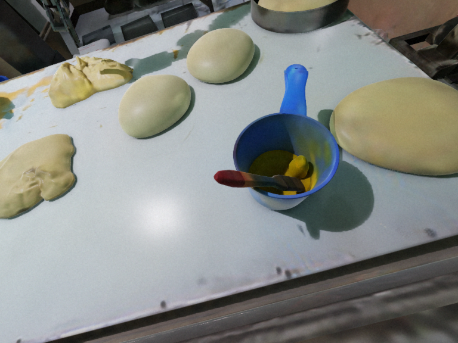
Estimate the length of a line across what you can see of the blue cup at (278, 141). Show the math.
Actual size ≈ 14.2 cm
Edge pixels: (233, 160), (321, 124)
Size in pixels = √((321 - 233)² + (160 - 124)²) = 95 px
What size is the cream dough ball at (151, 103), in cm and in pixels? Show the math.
Actual size ≈ 20.9 cm
Edge pixels: (118, 120), (189, 85)
Size in pixels = √((189 - 118)² + (120 - 85)²) = 79 px
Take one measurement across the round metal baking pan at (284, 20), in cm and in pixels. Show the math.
Actual size ≈ 28.0 cm
Edge pixels: (251, 16), (340, 16)
Size in pixels = 340 - 251 = 89 px
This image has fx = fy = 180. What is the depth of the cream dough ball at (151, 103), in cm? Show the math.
Depth = focal length · actual size / size in pixels = 180 · 20.9 / 79 = 47.6 cm
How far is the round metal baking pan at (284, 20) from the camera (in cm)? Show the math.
Depth = focal length · actual size / size in pixels = 180 · 28.0 / 89 = 56.6 cm
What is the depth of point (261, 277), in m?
0.301
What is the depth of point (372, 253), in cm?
29.1
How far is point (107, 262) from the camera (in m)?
0.353
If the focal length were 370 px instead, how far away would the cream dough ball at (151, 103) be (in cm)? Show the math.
Depth = focal length · actual size / size in pixels = 370 · 20.9 / 79 = 97.9 cm
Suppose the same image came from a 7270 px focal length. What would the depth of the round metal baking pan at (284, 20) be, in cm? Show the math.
Depth = focal length · actual size / size in pixels = 7270 · 28.0 / 89 = 2287.2 cm
